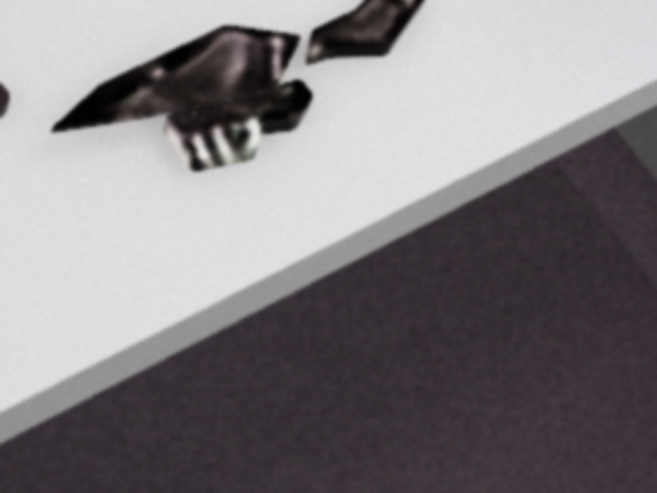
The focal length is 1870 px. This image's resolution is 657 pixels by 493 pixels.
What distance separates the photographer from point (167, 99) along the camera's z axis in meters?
0.585

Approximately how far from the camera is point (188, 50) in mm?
592

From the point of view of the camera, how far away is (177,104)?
585 mm

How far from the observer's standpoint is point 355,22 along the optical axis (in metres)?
0.631

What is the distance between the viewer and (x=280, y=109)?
0.604 meters

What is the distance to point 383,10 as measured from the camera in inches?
25.06

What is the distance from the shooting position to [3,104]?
58.5 cm
